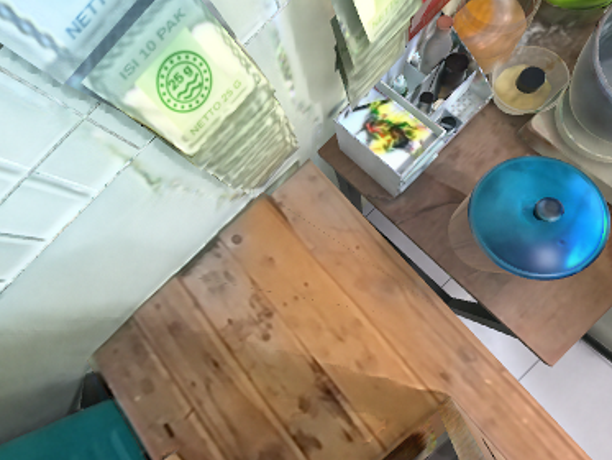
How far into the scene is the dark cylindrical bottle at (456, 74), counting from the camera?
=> 17.6 inches.
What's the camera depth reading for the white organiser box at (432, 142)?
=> 17.0 inches.
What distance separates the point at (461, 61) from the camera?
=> 17.5 inches.
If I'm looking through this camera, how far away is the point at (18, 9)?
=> 5.9 inches.
